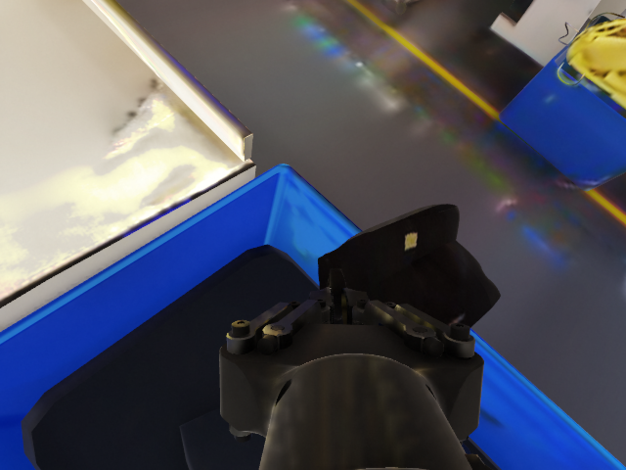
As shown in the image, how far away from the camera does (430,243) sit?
359mm

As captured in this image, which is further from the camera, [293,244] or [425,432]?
[293,244]

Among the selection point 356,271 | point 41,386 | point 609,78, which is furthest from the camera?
point 609,78

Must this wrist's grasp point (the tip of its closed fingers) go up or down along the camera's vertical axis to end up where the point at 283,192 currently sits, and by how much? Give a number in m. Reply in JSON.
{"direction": "up", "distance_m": 0.094}

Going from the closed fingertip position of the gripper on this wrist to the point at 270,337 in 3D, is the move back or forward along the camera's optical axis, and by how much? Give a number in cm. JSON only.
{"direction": "back", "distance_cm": 11.9}

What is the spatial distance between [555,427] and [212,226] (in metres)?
0.42

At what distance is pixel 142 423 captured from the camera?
0.34 metres

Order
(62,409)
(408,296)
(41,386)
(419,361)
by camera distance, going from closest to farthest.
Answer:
(419,361) < (408,296) < (62,409) < (41,386)

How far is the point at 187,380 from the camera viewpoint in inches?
14.47

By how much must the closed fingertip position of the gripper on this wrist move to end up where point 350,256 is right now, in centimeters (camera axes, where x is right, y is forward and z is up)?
(1.3, 2.0, 2.3)

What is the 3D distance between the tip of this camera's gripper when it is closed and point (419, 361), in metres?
0.12

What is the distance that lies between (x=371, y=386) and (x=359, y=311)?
0.09 m

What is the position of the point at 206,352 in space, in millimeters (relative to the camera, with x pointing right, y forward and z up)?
(-126, 384, -139)

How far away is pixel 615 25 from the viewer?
1.35 metres

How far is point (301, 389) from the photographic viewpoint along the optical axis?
0.262 feet

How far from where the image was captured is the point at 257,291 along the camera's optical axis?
427mm

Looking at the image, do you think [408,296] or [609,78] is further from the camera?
[609,78]

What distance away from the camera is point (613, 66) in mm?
1319

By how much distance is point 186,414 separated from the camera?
35.4 cm

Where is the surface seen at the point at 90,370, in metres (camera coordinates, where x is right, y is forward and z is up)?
(-0.246, 0.359, -0.150)

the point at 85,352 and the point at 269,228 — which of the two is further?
the point at 269,228

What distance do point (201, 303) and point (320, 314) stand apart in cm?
29.3

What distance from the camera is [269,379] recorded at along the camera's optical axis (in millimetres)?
100

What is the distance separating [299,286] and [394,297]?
17.6cm

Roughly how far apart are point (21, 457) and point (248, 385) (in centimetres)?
43.1

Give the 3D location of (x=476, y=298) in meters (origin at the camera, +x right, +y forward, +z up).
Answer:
(0.176, 0.349, -0.068)

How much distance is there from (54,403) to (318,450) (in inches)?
16.01
